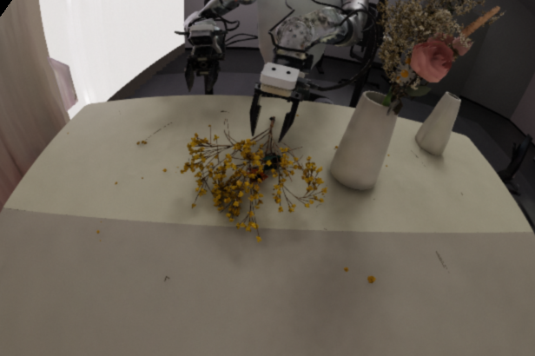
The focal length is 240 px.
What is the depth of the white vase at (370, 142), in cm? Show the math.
Actual span ≈ 6.8 cm
Edges: (344, 132), (388, 149)
Span in the image = sqrt((388 - 344)^2 + (149 - 132)^2) = 47 px
Depth = focal length * actual span / span in the image = 240 * 6.8 / 47 = 34.7 cm
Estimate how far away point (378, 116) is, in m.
0.28
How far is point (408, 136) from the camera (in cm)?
52.8
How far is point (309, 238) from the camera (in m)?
0.30
